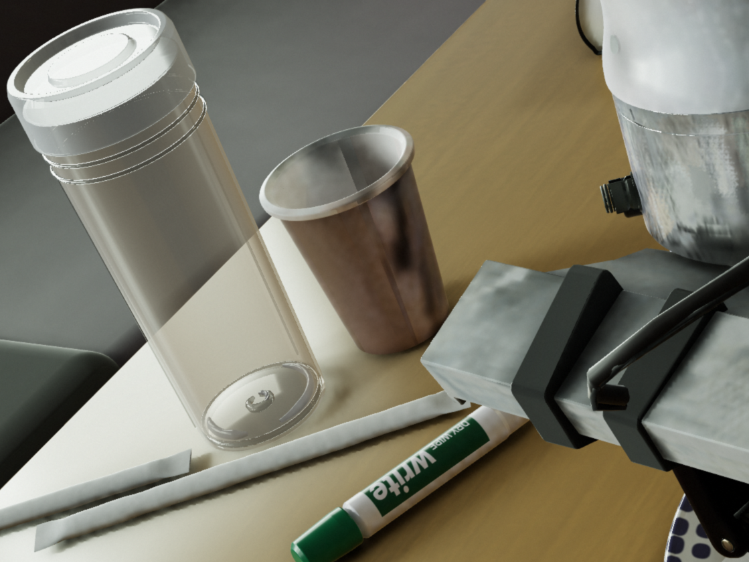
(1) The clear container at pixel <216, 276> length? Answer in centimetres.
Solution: In real life, the clear container at pixel <216, 276> is about 20.7 centimetres long.
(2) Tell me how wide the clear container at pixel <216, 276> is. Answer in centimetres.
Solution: The physical width of the clear container at pixel <216, 276> comes out to 6.9 centimetres.
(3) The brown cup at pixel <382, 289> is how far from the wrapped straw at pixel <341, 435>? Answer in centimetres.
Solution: The wrapped straw at pixel <341, 435> and the brown cup at pixel <382, 289> sit about 7.4 centimetres from each other.
